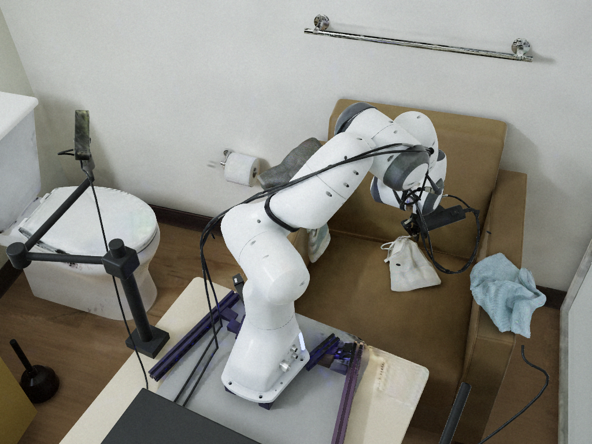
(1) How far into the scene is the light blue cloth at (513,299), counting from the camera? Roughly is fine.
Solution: 1.6 m
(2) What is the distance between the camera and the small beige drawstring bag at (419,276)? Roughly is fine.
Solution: 2.0 m
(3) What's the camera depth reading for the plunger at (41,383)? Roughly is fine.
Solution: 2.2 m
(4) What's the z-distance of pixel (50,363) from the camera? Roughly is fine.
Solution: 2.4 m
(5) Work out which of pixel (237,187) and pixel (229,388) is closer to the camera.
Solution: pixel (229,388)
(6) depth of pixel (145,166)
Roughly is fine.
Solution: 2.7 m
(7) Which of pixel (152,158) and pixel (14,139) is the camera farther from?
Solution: pixel (152,158)
